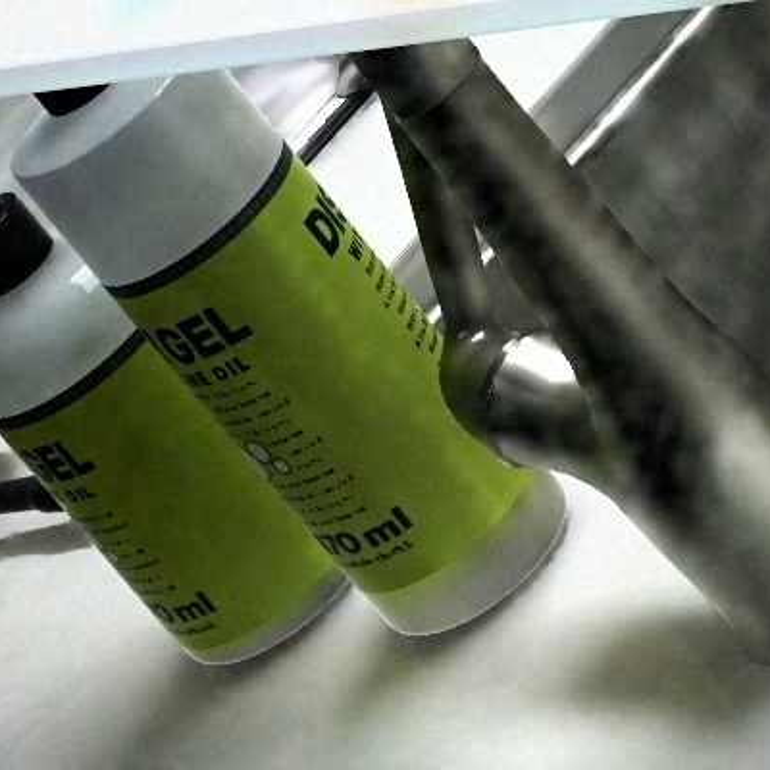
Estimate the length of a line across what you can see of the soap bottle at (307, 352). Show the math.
Physical size ≈ 17.8 cm
Opposite edges: (98, 96), (506, 595)
Size in the image = √((506 - 98)² + (595 - 96)²) = 645 px
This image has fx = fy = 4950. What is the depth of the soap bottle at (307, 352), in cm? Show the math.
Depth = focal length · physical size / size in the image = 4950 · 17.8 / 645 = 136.6 cm
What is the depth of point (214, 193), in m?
1.294
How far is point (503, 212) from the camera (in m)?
1.175
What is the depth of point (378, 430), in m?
1.324
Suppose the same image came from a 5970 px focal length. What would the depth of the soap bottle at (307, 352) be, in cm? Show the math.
Depth = focal length · physical size / size in the image = 5970 · 17.8 / 645 = 164.8 cm
